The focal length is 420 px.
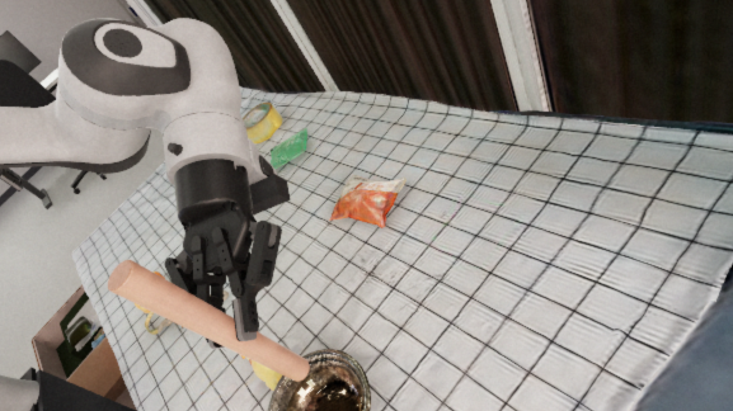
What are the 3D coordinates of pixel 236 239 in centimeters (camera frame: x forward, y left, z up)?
(38.4, 12.2, -3.2)

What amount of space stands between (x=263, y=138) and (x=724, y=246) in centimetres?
84.2

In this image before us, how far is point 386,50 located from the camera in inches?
34.35

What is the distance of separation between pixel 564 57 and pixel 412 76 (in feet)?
0.968

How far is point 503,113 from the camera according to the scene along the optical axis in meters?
0.667

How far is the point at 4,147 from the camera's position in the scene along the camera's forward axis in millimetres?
378

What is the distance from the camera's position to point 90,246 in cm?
109.4

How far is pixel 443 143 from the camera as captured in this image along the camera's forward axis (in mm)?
705

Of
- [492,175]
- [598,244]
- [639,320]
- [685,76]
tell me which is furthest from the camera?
[685,76]

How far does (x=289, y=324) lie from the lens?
23.58 inches

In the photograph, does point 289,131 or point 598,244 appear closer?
point 598,244

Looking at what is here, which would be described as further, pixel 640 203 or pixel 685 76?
pixel 685 76

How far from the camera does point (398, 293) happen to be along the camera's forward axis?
1.819 ft

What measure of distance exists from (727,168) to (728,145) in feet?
0.095

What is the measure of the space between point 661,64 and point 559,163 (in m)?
0.227

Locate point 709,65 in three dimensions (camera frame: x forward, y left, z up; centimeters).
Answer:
(64.1, -45.6, 18.7)

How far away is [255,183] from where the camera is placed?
47.0 centimetres
